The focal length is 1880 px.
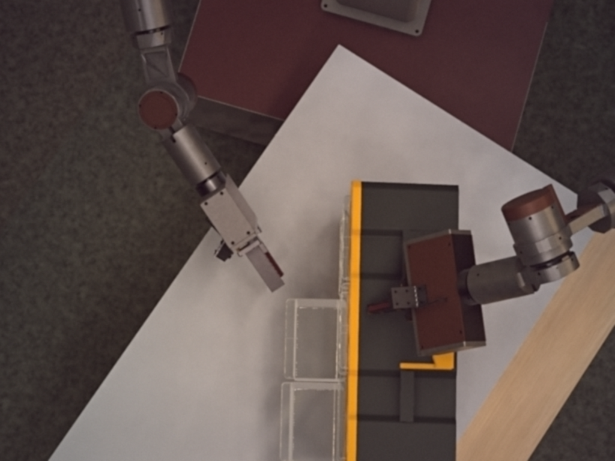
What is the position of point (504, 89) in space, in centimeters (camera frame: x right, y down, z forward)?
(33.3, -23.8, 316.6)

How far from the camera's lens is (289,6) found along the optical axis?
3.187 meters

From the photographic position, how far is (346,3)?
315.9 centimetres

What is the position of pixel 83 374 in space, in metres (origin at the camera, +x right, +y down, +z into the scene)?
(-0.406, 0.262, 3.402)

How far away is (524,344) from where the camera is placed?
9.386 feet

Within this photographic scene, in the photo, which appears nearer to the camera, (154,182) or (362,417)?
(362,417)

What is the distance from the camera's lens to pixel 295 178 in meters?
2.877

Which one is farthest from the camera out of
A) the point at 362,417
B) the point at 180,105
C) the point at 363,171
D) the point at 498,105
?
the point at 498,105

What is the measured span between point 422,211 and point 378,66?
26.29 inches

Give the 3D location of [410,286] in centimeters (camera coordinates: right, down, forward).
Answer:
(13.4, 7.3, 243.6)

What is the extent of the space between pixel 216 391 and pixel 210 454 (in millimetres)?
95

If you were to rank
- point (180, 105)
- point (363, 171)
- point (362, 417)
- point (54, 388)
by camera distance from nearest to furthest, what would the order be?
point (362, 417) < point (180, 105) < point (363, 171) < point (54, 388)

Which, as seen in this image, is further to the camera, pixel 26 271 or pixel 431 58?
pixel 26 271

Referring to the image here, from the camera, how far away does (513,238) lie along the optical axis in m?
2.295

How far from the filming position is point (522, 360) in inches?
112.47

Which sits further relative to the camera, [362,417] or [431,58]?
[431,58]

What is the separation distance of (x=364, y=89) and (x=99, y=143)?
2.438 ft

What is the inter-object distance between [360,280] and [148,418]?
0.471 metres

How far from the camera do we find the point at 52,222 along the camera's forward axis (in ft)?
11.308

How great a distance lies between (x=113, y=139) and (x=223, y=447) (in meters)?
0.857

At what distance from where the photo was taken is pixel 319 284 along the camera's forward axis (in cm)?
285.2

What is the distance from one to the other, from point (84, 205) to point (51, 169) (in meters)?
0.093

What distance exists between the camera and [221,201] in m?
2.653
